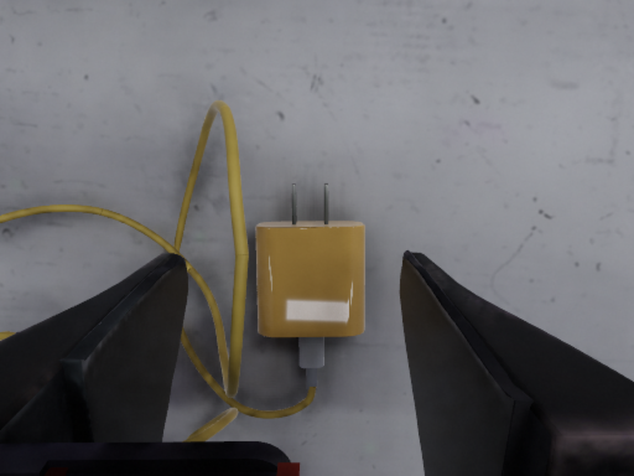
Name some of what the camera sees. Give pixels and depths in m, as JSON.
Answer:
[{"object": "yellow plug", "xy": [299, 263], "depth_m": 0.181}, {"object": "yellow cable", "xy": [233, 378], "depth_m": 0.125}]

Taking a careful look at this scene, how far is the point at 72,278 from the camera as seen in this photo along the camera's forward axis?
0.208 m

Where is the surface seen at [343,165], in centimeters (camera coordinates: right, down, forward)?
(1.1, -3.1, 20.4)

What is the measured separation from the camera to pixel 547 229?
0.686 ft

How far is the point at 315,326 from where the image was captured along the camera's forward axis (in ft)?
0.604

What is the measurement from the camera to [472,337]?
0.290 feet

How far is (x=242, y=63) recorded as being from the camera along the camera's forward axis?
19.9cm

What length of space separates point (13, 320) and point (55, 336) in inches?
5.90

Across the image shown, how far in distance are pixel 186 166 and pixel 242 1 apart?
0.070 m

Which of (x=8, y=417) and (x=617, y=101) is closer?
(x=8, y=417)

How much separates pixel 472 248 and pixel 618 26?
0.355 feet

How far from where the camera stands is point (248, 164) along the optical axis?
204 mm

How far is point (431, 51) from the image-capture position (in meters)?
0.200

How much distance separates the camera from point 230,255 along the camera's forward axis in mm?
208

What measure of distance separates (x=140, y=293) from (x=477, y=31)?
17.0 cm

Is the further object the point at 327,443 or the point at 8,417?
the point at 327,443

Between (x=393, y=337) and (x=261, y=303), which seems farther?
(x=393, y=337)

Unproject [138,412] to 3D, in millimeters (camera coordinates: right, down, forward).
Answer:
(-38, 37, 104)
